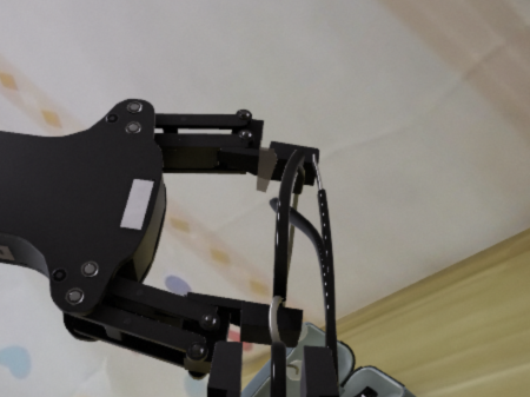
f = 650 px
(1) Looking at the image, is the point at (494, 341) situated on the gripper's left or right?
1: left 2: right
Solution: 2
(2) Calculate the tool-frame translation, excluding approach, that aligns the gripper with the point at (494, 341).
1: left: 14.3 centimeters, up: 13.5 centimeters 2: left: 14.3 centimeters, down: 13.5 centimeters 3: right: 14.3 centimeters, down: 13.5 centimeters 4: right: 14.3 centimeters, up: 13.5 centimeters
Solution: 3
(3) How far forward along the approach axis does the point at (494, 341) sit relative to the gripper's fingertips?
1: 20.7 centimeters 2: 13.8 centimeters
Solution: 1
